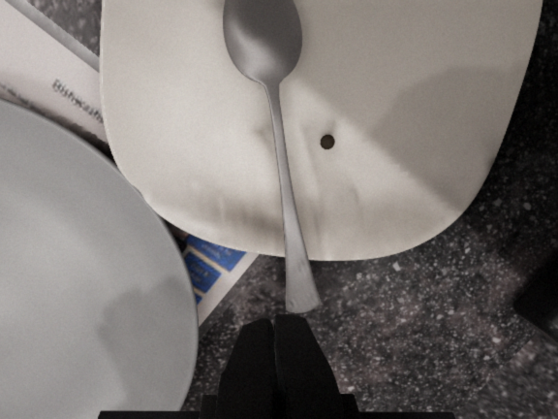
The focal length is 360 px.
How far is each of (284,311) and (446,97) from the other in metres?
0.157

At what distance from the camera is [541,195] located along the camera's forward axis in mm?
240

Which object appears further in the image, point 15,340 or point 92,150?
point 15,340

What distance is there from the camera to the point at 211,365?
235mm

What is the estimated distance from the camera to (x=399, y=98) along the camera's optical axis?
20.5 cm

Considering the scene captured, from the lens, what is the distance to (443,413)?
10.6 centimetres

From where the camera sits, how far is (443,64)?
202 mm

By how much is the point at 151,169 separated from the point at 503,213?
21.6cm

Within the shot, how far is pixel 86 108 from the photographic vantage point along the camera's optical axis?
0.184 meters

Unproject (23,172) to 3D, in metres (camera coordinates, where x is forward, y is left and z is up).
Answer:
(0.177, 0.132, 0.019)

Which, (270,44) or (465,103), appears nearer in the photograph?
(270,44)

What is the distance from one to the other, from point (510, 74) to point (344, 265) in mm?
136

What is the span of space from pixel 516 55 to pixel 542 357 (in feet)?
0.695

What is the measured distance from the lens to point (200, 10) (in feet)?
0.578

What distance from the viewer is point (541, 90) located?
22.3 cm

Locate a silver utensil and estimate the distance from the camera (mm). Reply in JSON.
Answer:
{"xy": [261, 48], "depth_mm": 175}

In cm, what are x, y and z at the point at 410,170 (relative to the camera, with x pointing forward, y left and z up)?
(21.3, -7.5, 2.3)
